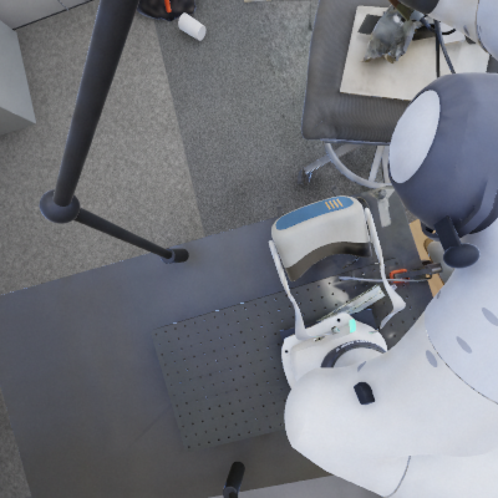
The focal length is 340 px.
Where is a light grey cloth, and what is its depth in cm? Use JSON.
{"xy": [386, 45], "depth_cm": 72.7}
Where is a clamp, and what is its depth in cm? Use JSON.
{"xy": [437, 269], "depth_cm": 69.6}
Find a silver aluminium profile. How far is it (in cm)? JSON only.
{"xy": [357, 301], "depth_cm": 72.5}
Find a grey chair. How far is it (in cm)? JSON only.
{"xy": [333, 120], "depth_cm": 78.0}
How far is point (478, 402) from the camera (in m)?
0.241
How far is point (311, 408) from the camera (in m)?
0.363
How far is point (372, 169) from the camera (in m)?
1.252
